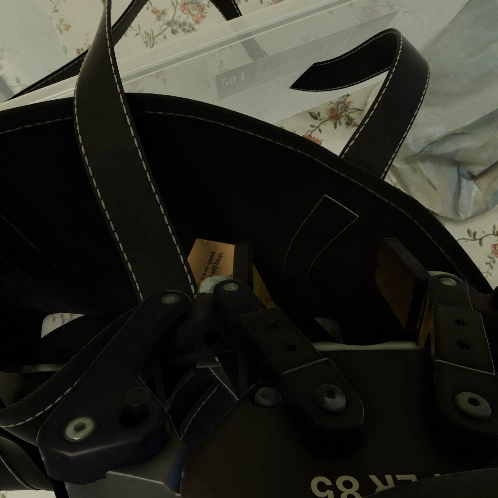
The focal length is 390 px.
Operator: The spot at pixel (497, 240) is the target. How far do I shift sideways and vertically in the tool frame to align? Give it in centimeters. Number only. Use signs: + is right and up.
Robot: 29.0, -11.8
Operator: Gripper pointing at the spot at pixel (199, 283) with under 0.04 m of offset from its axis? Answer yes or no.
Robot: no
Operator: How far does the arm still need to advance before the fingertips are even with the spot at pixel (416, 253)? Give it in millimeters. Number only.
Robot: 30
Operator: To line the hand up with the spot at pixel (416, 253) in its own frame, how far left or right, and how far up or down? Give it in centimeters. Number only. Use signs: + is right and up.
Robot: 6.1, -1.3
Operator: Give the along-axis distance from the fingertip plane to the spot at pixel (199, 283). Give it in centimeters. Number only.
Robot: 6.5
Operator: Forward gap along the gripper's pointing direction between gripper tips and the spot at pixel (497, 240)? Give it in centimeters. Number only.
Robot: 29.2
